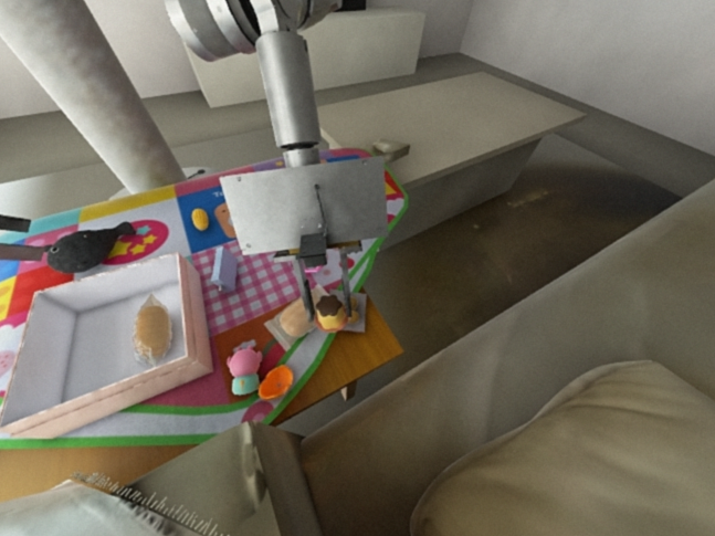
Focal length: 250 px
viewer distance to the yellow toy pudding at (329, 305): 31.6 cm
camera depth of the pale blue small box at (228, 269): 43.7 cm
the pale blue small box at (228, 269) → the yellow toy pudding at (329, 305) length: 23.3 cm
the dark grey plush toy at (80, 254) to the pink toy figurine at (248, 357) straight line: 36.9 cm
